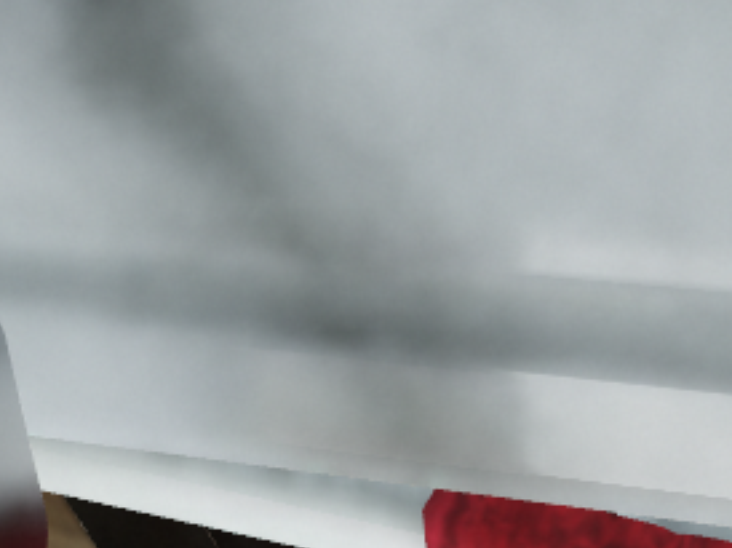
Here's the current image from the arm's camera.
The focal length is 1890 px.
How far away from the viewer does the spot at pixel (466, 455) sit? [cm] Number only. 23.6
depth of the spot at pixel (388, 73)
[cm] Number only. 23.0
If I'm looking through this camera, how far away is the spot at pixel (217, 20)? [cm] Number only. 23.7
Report the depth value at the spot at pixel (420, 68). [cm] Number only. 22.8
Based on this photo, what's the distance between the spot at pixel (271, 193) and the spot at pixel (466, 455)? [cm] Number only. 4.1
Guess how far the spot at pixel (719, 70) is from the lens. [cm] Number only. 21.4
Work out how far the spot at pixel (530, 429) is from the camera's viewpoint. [cm] Number only. 23.1
